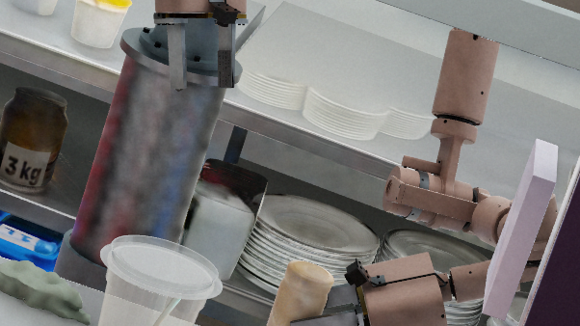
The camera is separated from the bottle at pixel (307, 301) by 313 cm.
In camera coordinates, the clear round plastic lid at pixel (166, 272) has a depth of 306 cm.
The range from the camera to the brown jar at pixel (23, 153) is 456 cm.
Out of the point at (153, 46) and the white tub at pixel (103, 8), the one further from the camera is the white tub at pixel (103, 8).
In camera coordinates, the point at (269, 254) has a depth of 456 cm.
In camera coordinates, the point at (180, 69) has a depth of 324 cm.
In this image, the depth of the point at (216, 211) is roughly 454 cm.
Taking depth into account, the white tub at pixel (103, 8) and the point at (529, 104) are 103 cm apart.
